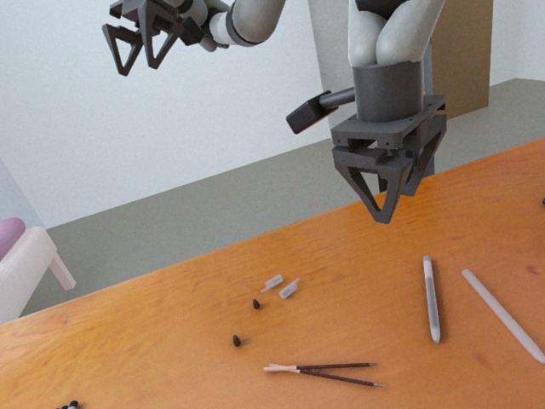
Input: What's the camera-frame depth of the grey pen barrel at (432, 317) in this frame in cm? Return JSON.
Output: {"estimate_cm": 37.2}
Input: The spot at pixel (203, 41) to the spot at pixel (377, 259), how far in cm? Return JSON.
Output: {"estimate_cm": 66.6}
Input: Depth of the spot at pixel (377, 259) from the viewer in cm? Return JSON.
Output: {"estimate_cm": 48.5}
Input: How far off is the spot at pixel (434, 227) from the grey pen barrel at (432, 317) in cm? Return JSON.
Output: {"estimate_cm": 18.3}
